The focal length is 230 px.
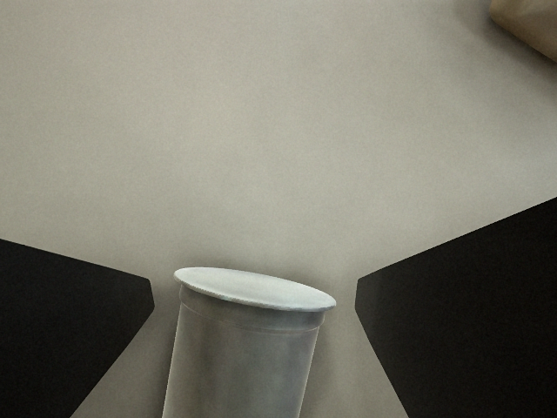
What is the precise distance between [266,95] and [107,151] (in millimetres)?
86

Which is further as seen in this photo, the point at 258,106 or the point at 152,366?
the point at 258,106

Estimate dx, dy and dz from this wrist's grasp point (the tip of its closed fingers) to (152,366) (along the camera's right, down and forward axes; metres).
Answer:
(-0.039, 0.031, 0.010)

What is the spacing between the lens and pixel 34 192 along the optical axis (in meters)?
0.10

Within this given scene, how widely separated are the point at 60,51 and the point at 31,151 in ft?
0.20

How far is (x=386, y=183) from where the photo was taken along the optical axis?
0.12 metres

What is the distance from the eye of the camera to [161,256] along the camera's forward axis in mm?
96

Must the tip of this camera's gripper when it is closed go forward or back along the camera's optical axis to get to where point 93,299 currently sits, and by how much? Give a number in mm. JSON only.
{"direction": "back", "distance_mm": 23}

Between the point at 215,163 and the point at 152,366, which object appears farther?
the point at 215,163

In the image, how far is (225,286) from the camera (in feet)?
0.20

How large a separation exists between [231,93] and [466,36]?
177 mm

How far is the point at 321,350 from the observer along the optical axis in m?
0.09

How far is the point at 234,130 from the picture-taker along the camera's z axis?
11.9cm

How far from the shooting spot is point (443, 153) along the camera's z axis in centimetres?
12.9

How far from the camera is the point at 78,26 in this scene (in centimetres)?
12.8

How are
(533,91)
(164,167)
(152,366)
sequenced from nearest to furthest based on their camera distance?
(152,366), (164,167), (533,91)

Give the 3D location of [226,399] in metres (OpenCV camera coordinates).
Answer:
(-0.011, 0.042, 0.050)

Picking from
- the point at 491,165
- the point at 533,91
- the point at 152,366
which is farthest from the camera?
the point at 533,91

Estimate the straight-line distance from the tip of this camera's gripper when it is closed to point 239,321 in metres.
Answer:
0.02

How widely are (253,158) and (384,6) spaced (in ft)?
0.52

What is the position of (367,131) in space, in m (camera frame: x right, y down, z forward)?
(0.050, -0.043, 0.128)

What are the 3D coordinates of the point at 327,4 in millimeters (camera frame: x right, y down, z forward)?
(34, -142, 157)

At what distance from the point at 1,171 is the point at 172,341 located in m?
0.11

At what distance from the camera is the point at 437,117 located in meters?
0.14

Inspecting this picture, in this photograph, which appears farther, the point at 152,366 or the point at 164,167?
the point at 164,167

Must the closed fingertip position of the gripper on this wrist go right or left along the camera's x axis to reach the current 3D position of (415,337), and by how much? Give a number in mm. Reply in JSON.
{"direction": "right", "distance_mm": 34}

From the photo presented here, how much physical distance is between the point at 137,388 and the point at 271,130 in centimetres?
12.4
